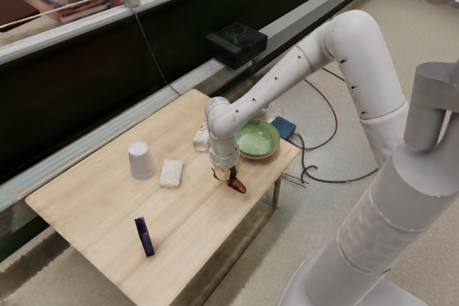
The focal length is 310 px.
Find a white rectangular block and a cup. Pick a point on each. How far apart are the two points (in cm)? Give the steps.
White rectangular block: at (168, 177), depth ~ 109.1 cm
Cup: at (144, 166), depth ~ 105.5 cm
Offset across the image ~ 8.1 cm
Depth offset = 109.1 - 105.5 = 3.6 cm
Distance = sqrt(offset across the image**2 + depth offset**2) = sqrt(8.1**2 + 3.6**2) = 8.9 cm
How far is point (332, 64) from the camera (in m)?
2.62
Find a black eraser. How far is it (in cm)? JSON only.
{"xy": [143, 238], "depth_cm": 83.5}
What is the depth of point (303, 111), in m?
2.16
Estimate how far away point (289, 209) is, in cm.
162.4
